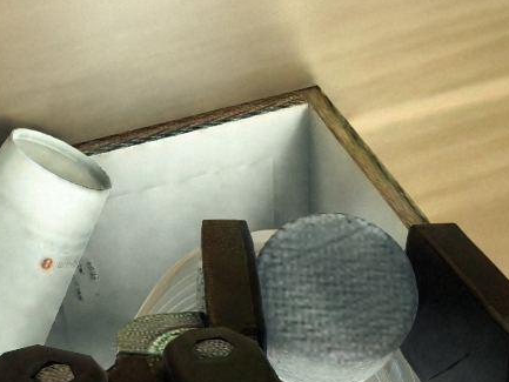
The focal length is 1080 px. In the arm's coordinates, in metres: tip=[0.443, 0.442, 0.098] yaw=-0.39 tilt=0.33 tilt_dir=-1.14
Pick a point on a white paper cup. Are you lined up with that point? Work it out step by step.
White paper cup: at (54, 212)
Spot straight below the gripper: (301, 242)
Offset right in the picture ~ 0.014 m (as if seen from straight overhead; perspective puts the point's pixel left of the landing spot)
Offset up in the picture ~ -0.207 m (as if seen from straight overhead; perspective puts the point's pixel above the landing spot)
Picture right, in the arm's axes = (cos(yaw), sin(yaw)) = (cos(-0.39), sin(-0.39)) = (0.925, -0.380)
Picture up, in the arm's axes = (-sin(yaw), cos(yaw)) = (0.380, 0.925)
Move = offset right * picture right + offset up * picture up = 0.014 * (0.925, -0.380) + (-0.207) * (0.380, 0.925) = (-0.066, -0.197) m
Goal = tip + move = (0.443, 0.442) + (-0.066, -0.197) = (0.377, 0.245) m
Length of the move = sqrt((-0.066)**2 + (-0.197)**2) = 0.208 m
Lined up (within 0.02 m)? 0.208 >= 0.02, so no
